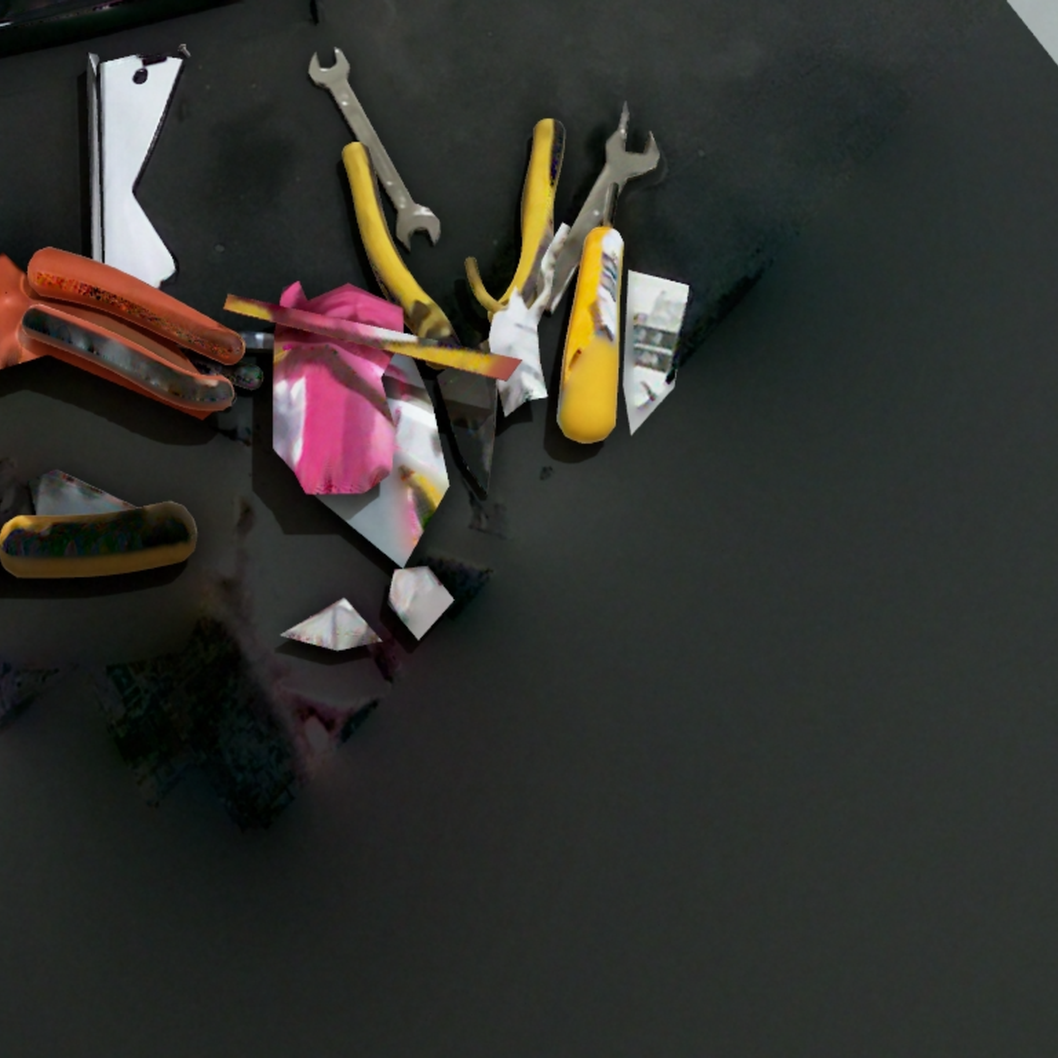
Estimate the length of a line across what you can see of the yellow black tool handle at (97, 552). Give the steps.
Actual size ≈ 2.9 cm
Endpoints: (94, 513), (100, 575)
Size in the image = sqrt((100 - 94)^2 + (575 - 513)^2) = 62 px
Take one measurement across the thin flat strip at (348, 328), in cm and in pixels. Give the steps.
Actual size ≈ 14.0 cm
Endpoints: (227, 298), (513, 370)
Size in the image = sqrt((513 - 227)^2 + (370 - 298)^2) = 295 px
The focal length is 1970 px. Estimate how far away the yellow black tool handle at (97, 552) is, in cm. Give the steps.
Depth = focal length * actual size / size in the image = 1970 * 2.9 / 62 = 92.1 cm
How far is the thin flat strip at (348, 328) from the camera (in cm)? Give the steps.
Depth = focal length * actual size / size in the image = 1970 * 14.0 / 295 = 93.5 cm
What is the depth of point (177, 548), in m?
0.918
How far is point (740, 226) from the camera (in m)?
0.971
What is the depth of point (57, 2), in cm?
101.9
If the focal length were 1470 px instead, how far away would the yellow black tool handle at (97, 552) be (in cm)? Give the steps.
Depth = focal length * actual size / size in the image = 1470 * 2.9 / 62 = 68.8 cm
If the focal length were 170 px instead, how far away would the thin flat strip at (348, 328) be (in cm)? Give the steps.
Depth = focal length * actual size / size in the image = 170 * 14.0 / 295 = 8.1 cm
